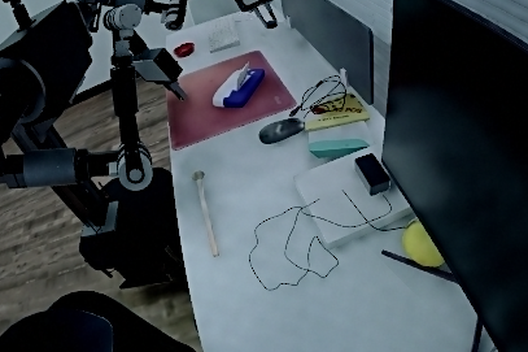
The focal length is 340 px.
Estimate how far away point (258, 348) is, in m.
0.519
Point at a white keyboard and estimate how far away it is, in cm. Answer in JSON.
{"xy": [226, 35], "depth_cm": 141.1}
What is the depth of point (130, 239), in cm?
122.8
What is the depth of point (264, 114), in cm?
98.9
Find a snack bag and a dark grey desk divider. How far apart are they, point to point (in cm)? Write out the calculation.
Snack bag: pixel (358, 114), depth ~ 90.2 cm
Dark grey desk divider: pixel (350, 57), depth ~ 93.7 cm
Offset in the image plane ~ 17.0 cm
Depth offset = 93.7 - 90.2 = 3.5 cm
Straight-line distance = sqrt(offset in the image plane**2 + depth offset**2) = sqrt(17.0**2 + 3.5**2) = 17.4 cm
